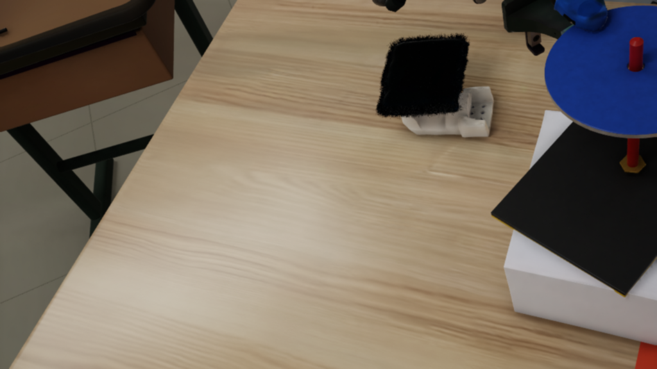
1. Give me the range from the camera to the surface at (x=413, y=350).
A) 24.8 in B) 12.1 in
A
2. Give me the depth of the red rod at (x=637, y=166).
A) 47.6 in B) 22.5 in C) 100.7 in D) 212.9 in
B
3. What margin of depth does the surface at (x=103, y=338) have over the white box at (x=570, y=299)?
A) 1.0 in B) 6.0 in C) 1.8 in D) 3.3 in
B
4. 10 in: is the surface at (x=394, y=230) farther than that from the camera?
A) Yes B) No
A
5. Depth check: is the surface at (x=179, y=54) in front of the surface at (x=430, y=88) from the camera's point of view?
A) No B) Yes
A
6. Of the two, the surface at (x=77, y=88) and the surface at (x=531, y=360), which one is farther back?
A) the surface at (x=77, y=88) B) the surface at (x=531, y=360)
A
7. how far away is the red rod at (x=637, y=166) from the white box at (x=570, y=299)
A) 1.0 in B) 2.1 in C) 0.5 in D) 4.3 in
D
